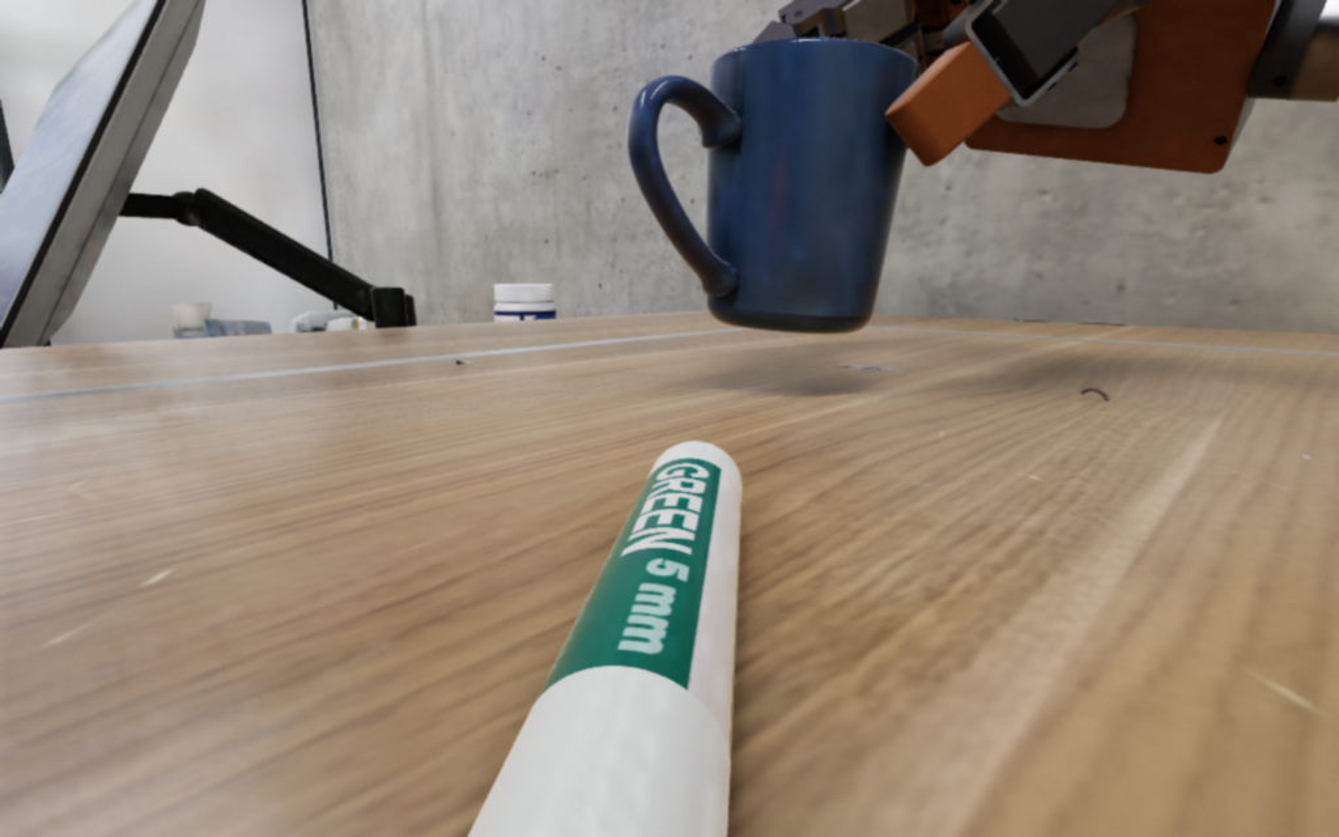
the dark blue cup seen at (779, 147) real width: 10.6 cm
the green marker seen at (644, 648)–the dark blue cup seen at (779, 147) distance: 22.4 cm
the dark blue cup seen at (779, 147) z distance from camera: 24.0 cm
